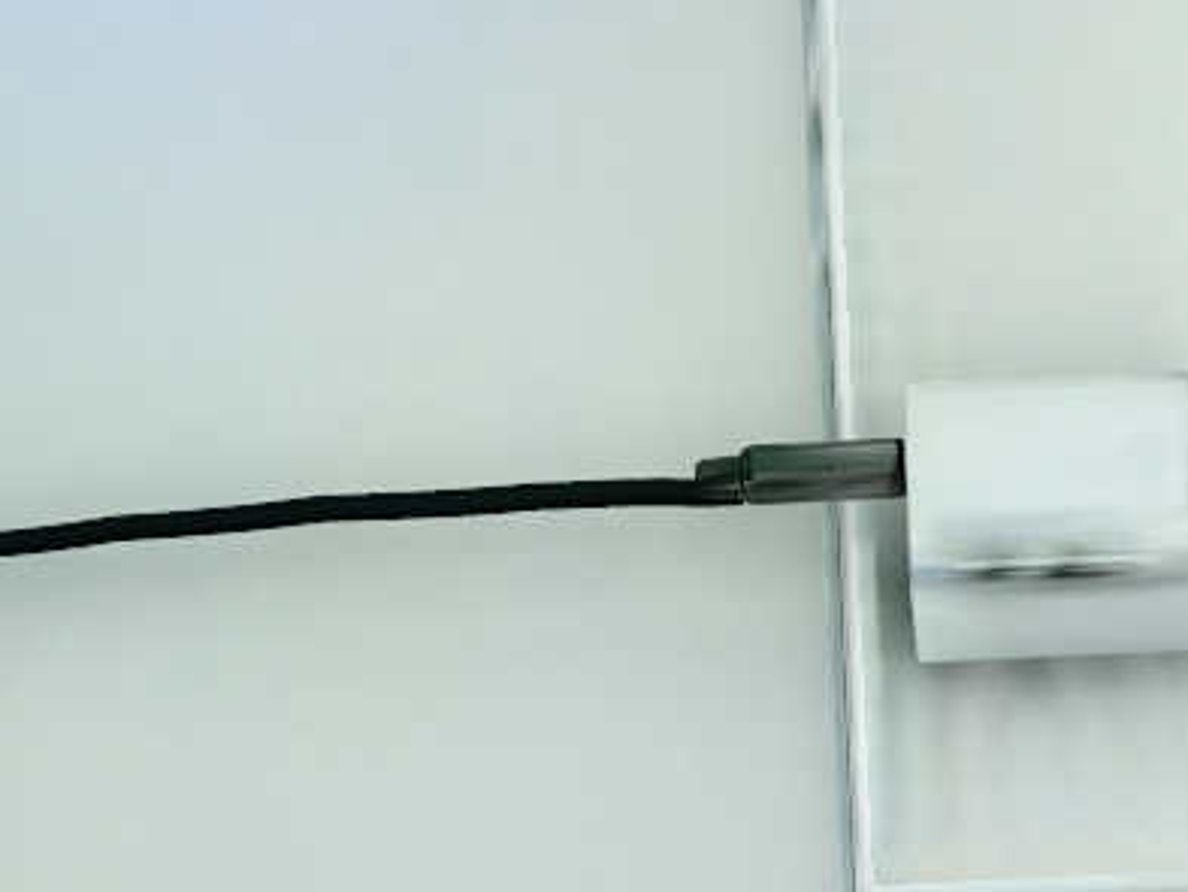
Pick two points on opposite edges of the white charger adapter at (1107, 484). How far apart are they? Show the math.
True span ≈ 4.3 cm
Edges: (1103, 375), (1115, 652)
Span in pixels = √((1115 − 1103)² + (652 − 375)²) = 277 px
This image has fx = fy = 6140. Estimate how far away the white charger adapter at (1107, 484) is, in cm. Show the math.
Depth = focal length × true span / span in pixels = 6140 × 4.3 / 277 = 95.3 cm
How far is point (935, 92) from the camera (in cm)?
100.5
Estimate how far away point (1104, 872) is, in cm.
93.3
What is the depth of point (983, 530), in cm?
92.5
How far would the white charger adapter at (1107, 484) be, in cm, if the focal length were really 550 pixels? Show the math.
Depth = focal length × true span / span in pixels = 550 × 4.3 / 277 = 8.5 cm
